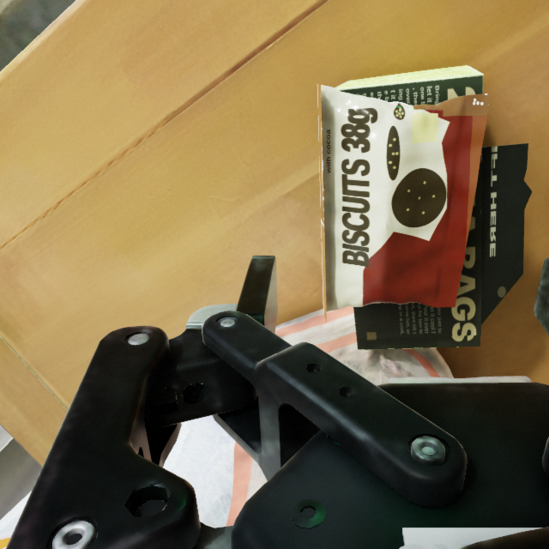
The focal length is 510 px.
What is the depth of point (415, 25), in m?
0.287
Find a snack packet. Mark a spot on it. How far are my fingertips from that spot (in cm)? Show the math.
Where the fingertips would meet: pixel (403, 267), depth ≈ 17.7 cm
Snack packet: pixel (402, 232), depth ≈ 22.0 cm
Ahead = object depth − fingertip depth = 22.0 − 17.7 = 4.3 cm
Right of the fingertips ≈ 0.4 cm
Down from the fingertips ≈ -1.6 cm
Total distance = √(ahead² + right² + down²) = √(4.3² + 0.4² + (-1.6)²) = 4.6 cm
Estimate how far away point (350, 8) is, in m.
0.289
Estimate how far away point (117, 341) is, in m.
0.108
